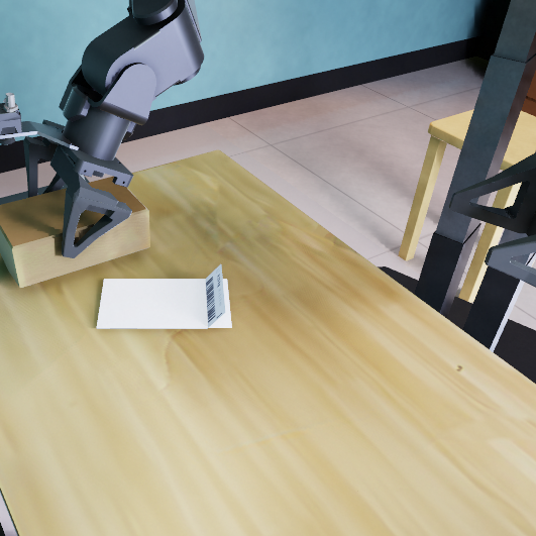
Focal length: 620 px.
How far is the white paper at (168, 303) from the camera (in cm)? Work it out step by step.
Real size ≈ 10.7 cm
Opposite edges: (100, 303), (206, 303)
Apparent size = 206 − 100 = 106 px
Depth = focal length × real size ÷ apparent size = 620 × 10.7 ÷ 106 = 62.6 cm
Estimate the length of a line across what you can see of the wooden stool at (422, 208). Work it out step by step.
Real size ≈ 45.8 cm
Opposite edges: (406, 261), (451, 116)
Apparent size = √((451 − 406)² + (261 − 116)²) = 152 px
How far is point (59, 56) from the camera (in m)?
2.251
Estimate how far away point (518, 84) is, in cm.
81.8
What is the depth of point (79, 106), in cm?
58.4
